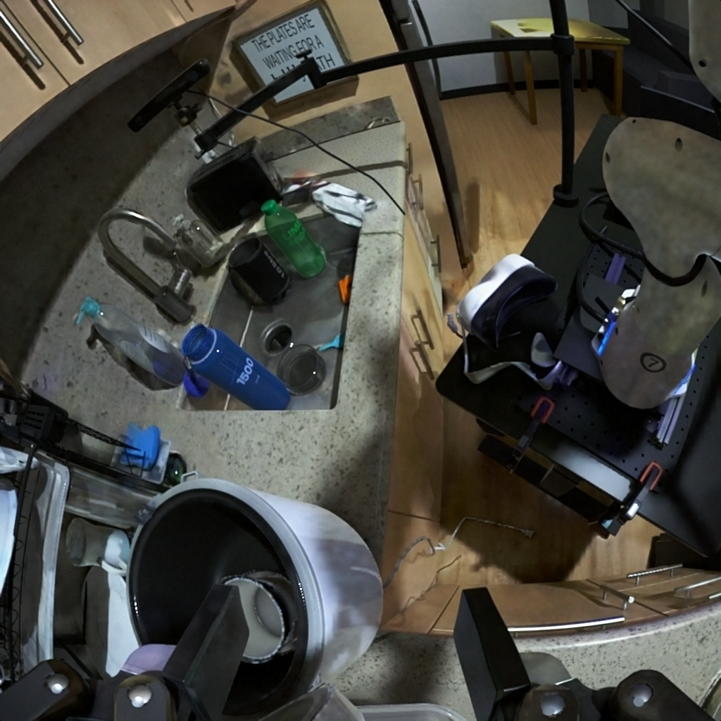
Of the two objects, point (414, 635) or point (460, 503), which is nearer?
point (414, 635)

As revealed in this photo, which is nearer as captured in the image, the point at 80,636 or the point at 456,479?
the point at 80,636

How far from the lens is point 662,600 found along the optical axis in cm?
38.0

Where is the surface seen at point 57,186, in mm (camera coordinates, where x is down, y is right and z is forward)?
(-370, -647, 484)

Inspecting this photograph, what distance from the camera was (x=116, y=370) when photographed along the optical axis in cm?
65.8

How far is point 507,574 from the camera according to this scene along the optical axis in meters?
1.001

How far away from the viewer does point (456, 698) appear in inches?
11.31

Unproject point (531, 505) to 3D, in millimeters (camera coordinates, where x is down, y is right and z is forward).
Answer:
(522, 615, 1089)

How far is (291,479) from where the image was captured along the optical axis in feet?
1.713

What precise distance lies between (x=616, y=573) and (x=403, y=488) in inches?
38.08

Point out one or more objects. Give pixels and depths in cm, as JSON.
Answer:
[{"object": "glass bowl", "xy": [301, 362], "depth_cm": 82.5}, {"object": "headset", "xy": [510, 279], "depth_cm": 56.2}, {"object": "black dish rack", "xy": [26, 561], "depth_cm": 29.9}, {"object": "blue water bottle", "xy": [220, 370], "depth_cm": 59.6}, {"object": "white rice cooker", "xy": [335, 564], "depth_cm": 29.3}, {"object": "black toaster", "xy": [254, 174], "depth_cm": 82.9}]

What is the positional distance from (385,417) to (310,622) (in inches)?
12.97

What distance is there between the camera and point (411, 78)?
2.814ft

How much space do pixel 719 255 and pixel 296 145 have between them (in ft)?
4.081

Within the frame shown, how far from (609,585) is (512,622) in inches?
17.22

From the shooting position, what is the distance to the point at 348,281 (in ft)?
2.922

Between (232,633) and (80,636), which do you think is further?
(80,636)

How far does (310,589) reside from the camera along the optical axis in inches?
9.38
